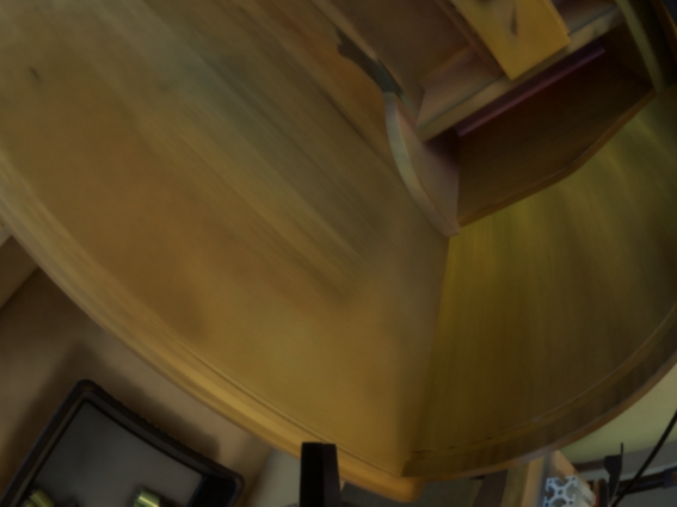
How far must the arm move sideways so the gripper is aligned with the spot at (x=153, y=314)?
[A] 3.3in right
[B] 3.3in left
B
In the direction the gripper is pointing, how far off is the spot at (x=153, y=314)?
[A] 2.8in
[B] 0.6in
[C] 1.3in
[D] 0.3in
A
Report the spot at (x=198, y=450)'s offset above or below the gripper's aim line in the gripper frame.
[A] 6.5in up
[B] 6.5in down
B
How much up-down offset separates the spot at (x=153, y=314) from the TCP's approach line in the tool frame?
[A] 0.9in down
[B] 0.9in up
B
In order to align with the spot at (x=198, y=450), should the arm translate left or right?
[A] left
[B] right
A
